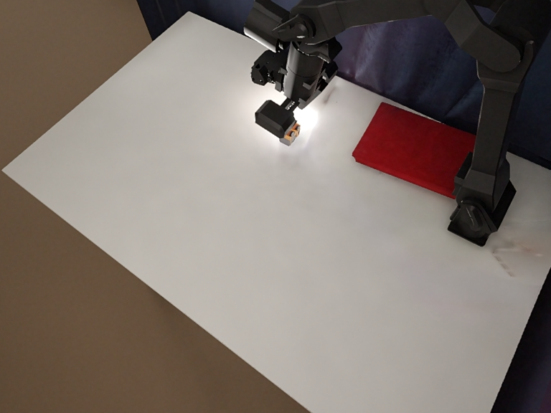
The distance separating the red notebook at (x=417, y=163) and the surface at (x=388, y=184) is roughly seven centimetres.
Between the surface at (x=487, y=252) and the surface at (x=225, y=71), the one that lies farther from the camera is the surface at (x=225, y=71).
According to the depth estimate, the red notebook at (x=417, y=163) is seventy-eight centimetres from the camera.
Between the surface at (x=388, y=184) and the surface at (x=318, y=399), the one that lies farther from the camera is the surface at (x=388, y=184).
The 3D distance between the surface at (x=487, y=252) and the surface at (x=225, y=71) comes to sixty-seven centimetres.
